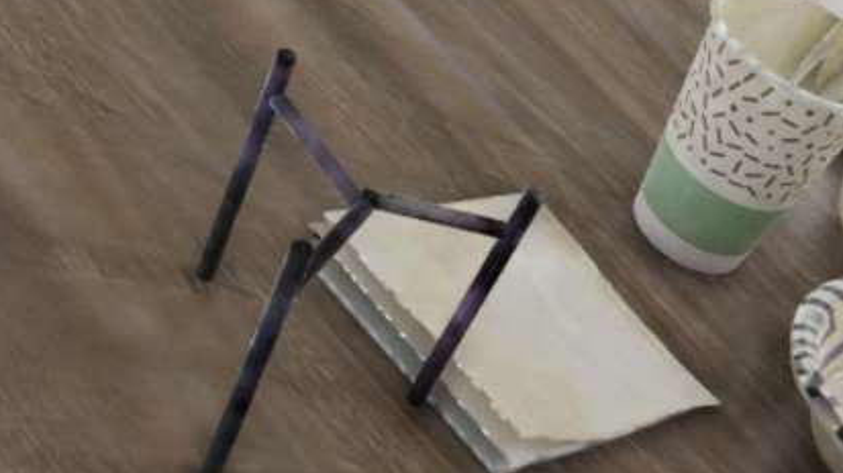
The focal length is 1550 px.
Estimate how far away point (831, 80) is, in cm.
69.7
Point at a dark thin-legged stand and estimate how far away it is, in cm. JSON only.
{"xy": [294, 268], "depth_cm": 45.3}
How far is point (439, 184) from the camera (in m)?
0.691
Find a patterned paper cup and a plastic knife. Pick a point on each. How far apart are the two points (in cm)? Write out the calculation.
Patterned paper cup: pixel (727, 184), depth: about 67.5 cm
Plastic knife: pixel (829, 39), depth: about 69.3 cm
Gap in the image plane: about 8.1 cm
Depth gap = 69.3 - 67.5 = 1.8 cm
Distance = sqrt(gap in the image plane^2 + depth gap^2) = sqrt(8.1^2 + 1.8^2) = 8.3 cm
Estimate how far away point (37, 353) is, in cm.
53.3
